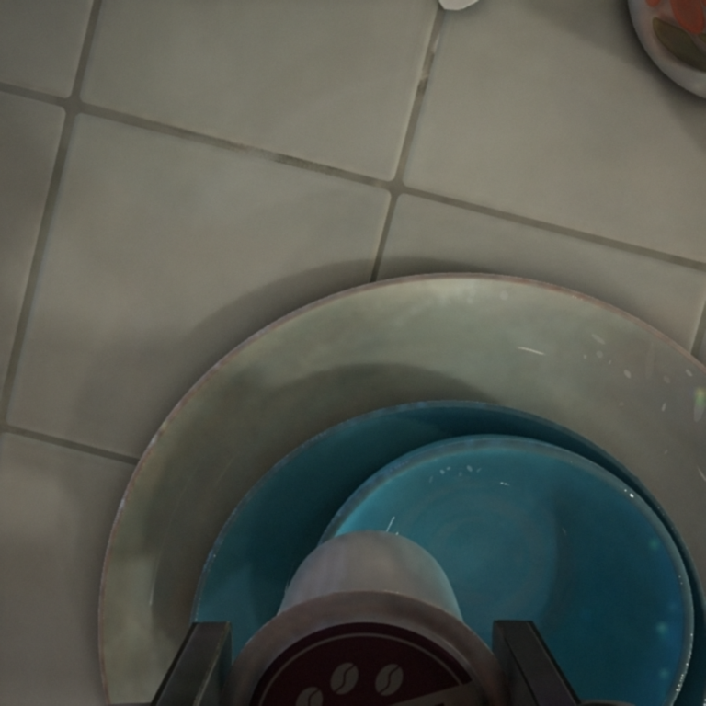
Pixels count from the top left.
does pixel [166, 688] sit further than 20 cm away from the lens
No
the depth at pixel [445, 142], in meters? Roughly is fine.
Roughly 0.27 m.
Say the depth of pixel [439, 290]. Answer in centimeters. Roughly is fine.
About 24 cm.
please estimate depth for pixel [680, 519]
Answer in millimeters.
Looks like 261 mm.
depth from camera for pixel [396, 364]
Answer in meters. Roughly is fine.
I'd say 0.26 m.
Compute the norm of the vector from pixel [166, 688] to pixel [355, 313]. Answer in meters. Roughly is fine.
My estimate is 0.14 m.
